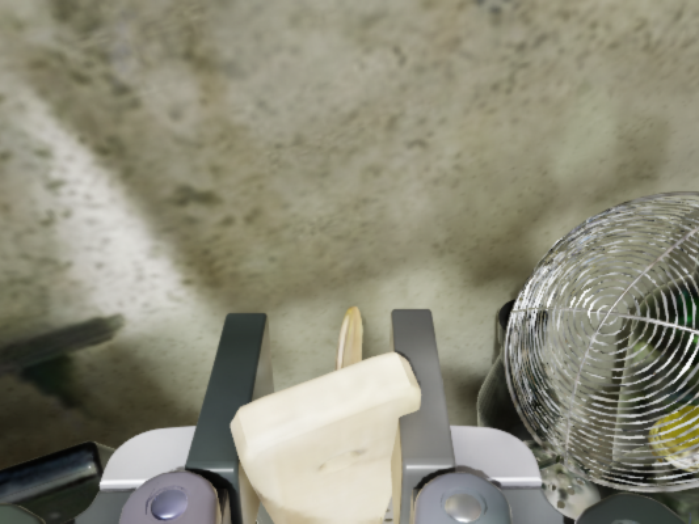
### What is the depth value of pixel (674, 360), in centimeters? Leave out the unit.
43

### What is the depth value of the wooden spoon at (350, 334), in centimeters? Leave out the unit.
39

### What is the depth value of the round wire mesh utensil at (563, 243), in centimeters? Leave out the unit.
36

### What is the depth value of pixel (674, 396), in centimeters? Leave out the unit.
45

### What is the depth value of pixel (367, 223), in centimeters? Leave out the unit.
37

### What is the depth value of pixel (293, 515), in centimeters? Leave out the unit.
13

